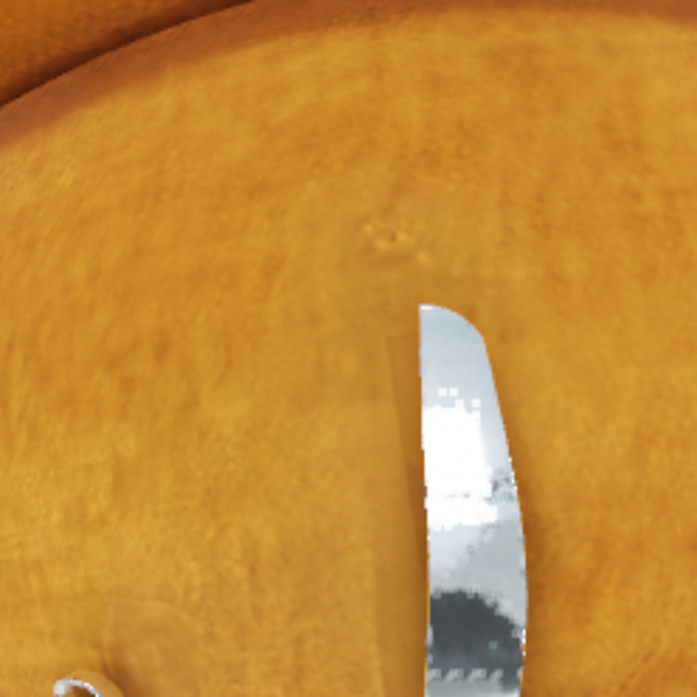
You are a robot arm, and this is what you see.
Estimate the camera's range to pixel (x=119, y=74). Don't use digits.

one hundred fifty-five millimetres

Length of the straight line joining pixel (x=127, y=602) and pixel (x=394, y=411)? Don't use digits.

seventy-four millimetres

which one is more distant pixel (x=111, y=141) or pixel (x=397, y=560)

pixel (x=111, y=141)

For this image, determine the depth of pixel (x=529, y=74). Don't use digits.

one hundred twenty-six millimetres

Give me the range from the camera to pixel (x=130, y=532). Don't use digits.

one hundred sixteen millimetres

How far from the camera would you say pixel (x=127, y=602) is? Don't use digits.

one hundred thirteen millimetres

Estimate depth: pixel (x=394, y=411). Don't use digits.

one hundred ten millimetres

how far is pixel (x=111, y=141) from pixel (x=119, y=74) in real life
Don't use digits.

twenty-nine millimetres

